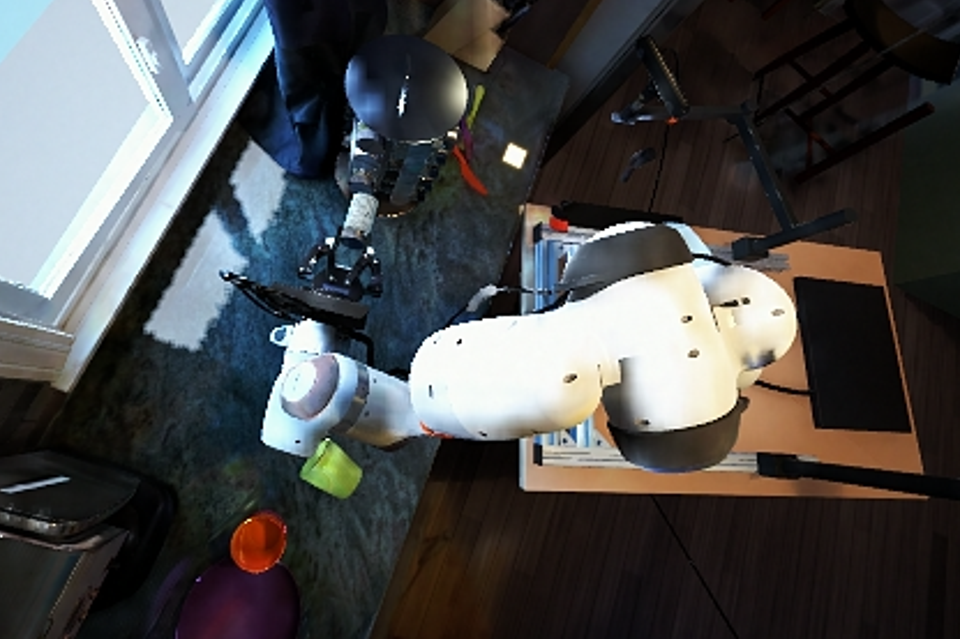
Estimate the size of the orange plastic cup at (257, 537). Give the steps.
Physical size ~ 9.2 cm
Opposite edges: (257, 514), (257, 572)
Size in pixels = 572 - 514 = 58 px
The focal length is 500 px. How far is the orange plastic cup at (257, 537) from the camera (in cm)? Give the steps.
Distance = focal length * physical size / size in pixels = 500 * 9.2 / 58 = 79.3 cm
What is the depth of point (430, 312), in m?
1.022
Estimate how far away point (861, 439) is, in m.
1.179
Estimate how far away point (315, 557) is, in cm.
86.8
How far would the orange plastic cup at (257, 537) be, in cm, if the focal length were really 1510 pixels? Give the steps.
Distance = focal length * physical size / size in pixels = 1510 * 9.2 / 58 = 239.5 cm
